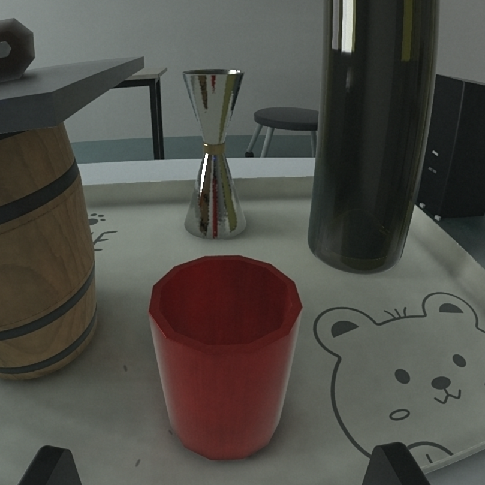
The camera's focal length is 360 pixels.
Question: Does the TCP fall short of the wine bottle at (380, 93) after 20 centimetres along its heading? Answer yes or no.
Answer: No.

Question: How far off is the red cup from the hand's fingertips?
Answer: Approx. 2.6 centimetres.

Question: From the jaws, how far left or right is the surface at (342, 279)?
Answer: Right 7.6 centimetres.

Question: What do the fingertips have to move, sideways, up/down and forward/back, to reach the jigger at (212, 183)?
Answer: Left 0.6 centimetres, up 5.6 centimetres and forward 19.1 centimetres.

Question: How far ahead of your fingertips is the surface at (144, 377), counting only the way the gripper faces?
Answer: Approx. 8.1 centimetres.

